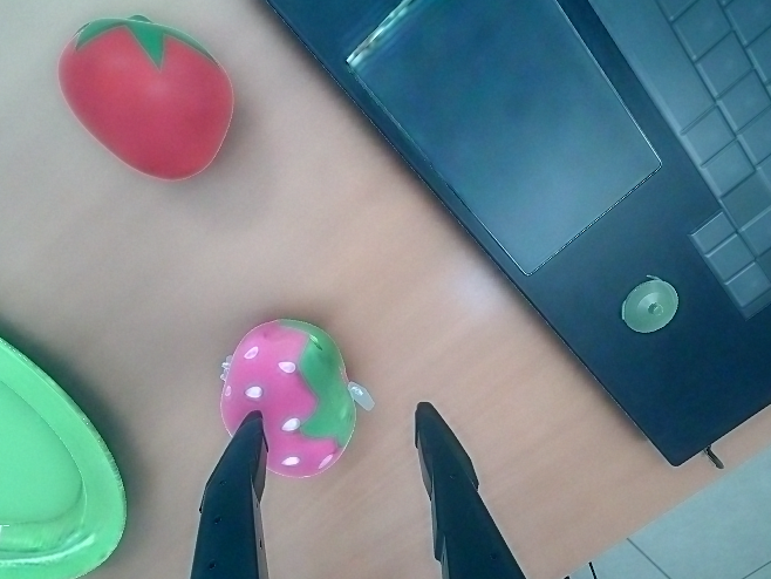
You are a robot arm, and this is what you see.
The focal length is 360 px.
the suction cup left or right of hand:
right
the red strawberry seen at 169,96 from fingertips, gripper axes:
2.6 inches left, 3.8 inches up and 1.7 inches forward
the pink strawberry seen at 304,417 side relative to gripper (left/right):
left
forward gap from the jaw tips along the gripper's axis to the pink strawberry seen at 304,417:
0.8 inches
the suction cup camera distance:
6.7 inches
